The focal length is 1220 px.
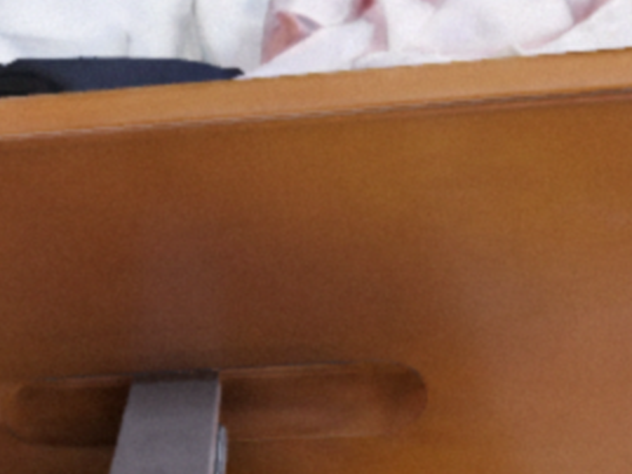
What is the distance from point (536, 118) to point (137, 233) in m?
0.089

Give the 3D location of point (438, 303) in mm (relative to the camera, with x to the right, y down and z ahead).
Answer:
(28, 15, 288)

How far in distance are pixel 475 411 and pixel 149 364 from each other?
0.081 m

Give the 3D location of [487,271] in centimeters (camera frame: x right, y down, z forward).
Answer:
(3.8, 0.8, 28.3)

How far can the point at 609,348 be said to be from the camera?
29.9 cm

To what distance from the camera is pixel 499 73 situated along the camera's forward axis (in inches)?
10.33

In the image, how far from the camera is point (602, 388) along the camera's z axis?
30.7 centimetres

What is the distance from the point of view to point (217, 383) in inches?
11.74

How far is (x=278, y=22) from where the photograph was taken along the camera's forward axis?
342mm

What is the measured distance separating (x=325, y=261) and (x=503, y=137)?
4.9 cm

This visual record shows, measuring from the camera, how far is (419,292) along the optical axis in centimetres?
28.5

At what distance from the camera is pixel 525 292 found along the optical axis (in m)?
0.287

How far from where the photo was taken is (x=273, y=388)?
1.034ft

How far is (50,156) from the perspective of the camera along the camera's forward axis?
25.7 centimetres

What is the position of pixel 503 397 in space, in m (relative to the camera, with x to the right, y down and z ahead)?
(0.045, 0.039, 0.307)
